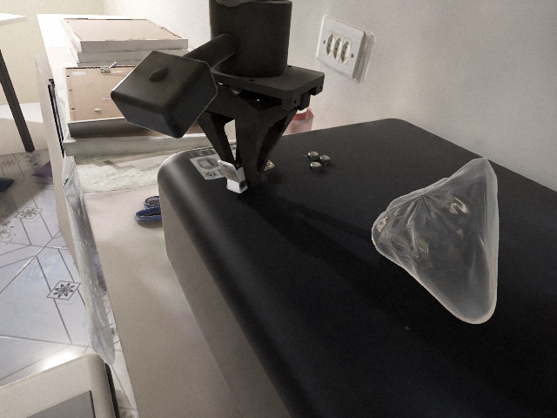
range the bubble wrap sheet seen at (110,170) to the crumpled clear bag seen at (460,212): 60.4 centimetres
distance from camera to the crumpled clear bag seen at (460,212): 20.3 centimetres
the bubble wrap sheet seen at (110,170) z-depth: 63.3 centimetres
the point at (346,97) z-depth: 65.6 centimetres
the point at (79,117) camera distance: 68.9 centimetres
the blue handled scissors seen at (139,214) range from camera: 53.0 centimetres
